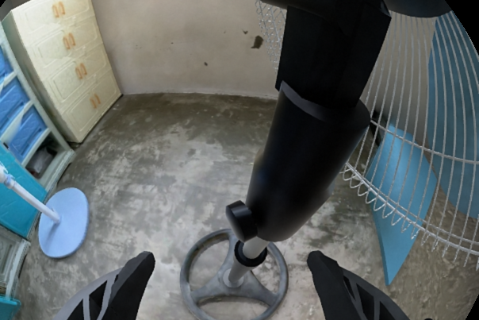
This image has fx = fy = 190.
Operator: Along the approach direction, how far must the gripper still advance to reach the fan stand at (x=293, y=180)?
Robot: 15 millimeters
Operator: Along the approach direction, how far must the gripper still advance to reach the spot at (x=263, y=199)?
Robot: 29 millimeters
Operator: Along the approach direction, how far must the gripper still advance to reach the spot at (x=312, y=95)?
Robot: 6 millimeters
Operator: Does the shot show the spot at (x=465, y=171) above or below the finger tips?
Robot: above
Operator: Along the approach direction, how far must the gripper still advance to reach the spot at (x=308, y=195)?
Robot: 17 millimeters
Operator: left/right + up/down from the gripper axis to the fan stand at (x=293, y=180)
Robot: 31 millimeters right; 41 millimeters up
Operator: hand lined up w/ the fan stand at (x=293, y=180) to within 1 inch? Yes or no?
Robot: no
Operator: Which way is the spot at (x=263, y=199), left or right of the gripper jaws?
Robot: right
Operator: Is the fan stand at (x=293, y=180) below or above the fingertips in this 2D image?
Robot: above
